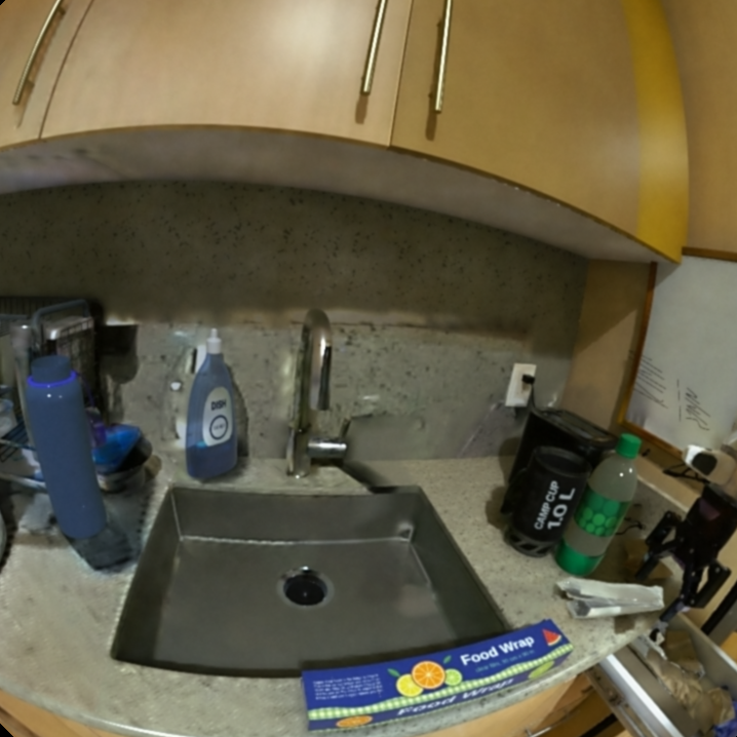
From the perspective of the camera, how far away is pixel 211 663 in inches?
15.17

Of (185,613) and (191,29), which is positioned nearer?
(191,29)

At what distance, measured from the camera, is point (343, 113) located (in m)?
0.335

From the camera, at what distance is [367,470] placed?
0.776m

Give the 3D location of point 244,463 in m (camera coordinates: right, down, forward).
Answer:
(-0.268, 0.205, 0.724)

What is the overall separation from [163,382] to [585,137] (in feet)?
2.946

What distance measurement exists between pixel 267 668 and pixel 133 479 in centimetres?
39.6

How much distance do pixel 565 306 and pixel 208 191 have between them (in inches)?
34.65

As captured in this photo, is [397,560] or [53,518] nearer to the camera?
[53,518]

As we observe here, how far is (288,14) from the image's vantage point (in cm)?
27.7

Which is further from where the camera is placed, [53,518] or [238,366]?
[238,366]

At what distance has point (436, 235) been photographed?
27.94 inches

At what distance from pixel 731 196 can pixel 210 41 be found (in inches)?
35.92

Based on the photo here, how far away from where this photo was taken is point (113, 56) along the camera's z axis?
239 mm

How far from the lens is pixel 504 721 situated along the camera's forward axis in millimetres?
384

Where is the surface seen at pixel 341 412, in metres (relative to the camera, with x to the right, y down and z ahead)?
(-0.059, 0.095, 0.771)

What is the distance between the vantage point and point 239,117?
0.312 metres
